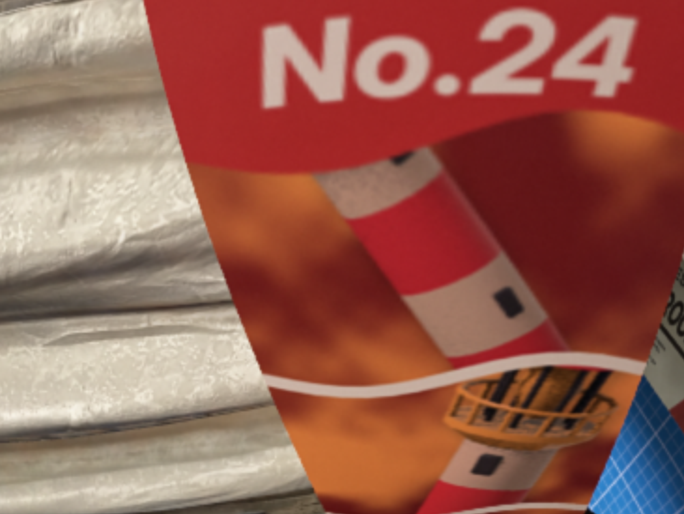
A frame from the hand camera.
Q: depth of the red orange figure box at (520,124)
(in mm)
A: 33
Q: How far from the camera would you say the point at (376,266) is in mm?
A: 43
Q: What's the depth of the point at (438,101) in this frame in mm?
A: 34
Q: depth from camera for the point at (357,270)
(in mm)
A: 43
